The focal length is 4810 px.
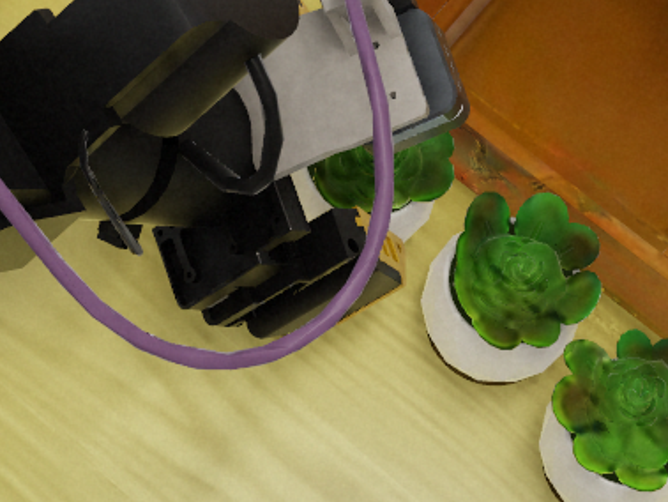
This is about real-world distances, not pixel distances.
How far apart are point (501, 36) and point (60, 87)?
29.8cm

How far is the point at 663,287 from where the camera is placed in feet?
5.990

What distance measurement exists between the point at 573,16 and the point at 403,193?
13.2 centimetres

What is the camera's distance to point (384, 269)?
176.7 cm

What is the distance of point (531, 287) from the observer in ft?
5.870

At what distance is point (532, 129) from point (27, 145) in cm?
29.2

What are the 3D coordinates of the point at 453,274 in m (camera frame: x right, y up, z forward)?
(0.045, -0.009, 1.811)

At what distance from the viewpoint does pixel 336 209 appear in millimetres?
1754

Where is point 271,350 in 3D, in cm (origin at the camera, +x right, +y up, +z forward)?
(-2.2, -3.4, 164.8)

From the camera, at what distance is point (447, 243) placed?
1826 mm

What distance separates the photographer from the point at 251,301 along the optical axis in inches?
69.30

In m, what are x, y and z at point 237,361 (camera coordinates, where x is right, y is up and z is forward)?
(-0.033, -0.038, 1.644)

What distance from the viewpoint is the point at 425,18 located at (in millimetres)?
1725

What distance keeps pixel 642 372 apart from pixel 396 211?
0.113 metres

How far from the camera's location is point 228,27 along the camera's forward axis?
1.626 meters

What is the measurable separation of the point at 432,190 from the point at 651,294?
0.321 feet

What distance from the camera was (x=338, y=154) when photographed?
1.801 meters
